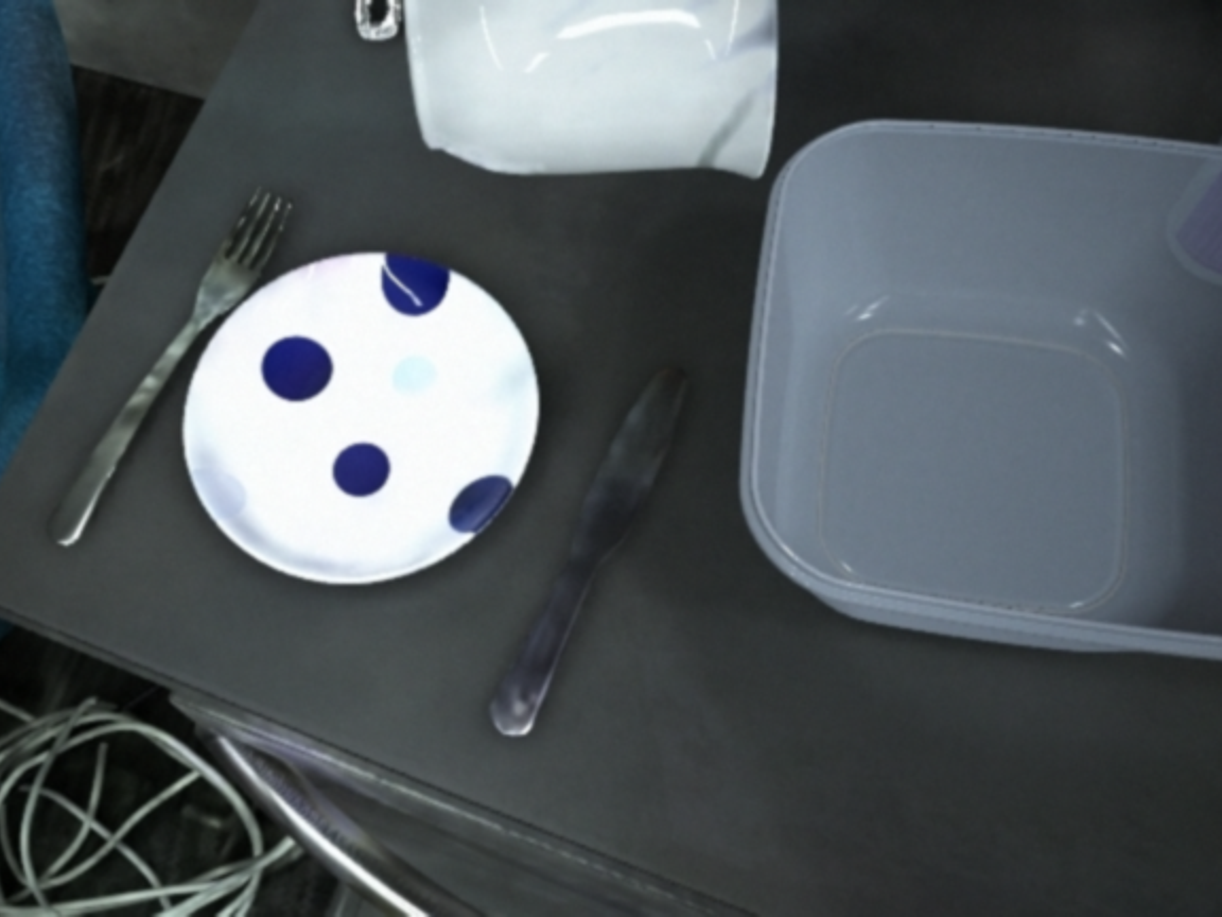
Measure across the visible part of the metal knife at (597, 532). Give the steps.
Physical size: about 15.8 cm
Opposite edges: (500, 732), (678, 368)
Size in pixels = sqrt((678 - 500)^2 + (732 - 368)^2) = 405 px
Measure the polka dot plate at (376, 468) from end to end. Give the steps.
Physical size: about 13.8 cm
Opposite edges: (235, 543), (485, 293)
Size in pixels = sqrt((485 - 235)^2 + (543 - 293)^2) = 354 px
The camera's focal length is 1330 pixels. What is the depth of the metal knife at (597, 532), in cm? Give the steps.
Depth = focal length * physical size / size in pixels = 1330 * 15.8 / 405 = 51.9 cm
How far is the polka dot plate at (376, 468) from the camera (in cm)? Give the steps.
Depth = focal length * physical size / size in pixels = 1330 * 13.8 / 354 = 51.8 cm
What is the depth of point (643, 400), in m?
0.520
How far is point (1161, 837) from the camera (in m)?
0.441
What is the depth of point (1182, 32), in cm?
55.9
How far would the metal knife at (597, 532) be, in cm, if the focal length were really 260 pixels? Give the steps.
Depth = focal length * physical size / size in pixels = 260 * 15.8 / 405 = 10.1 cm
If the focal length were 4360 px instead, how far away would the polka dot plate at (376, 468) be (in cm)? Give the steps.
Depth = focal length * physical size / size in pixels = 4360 * 13.8 / 354 = 170.0 cm
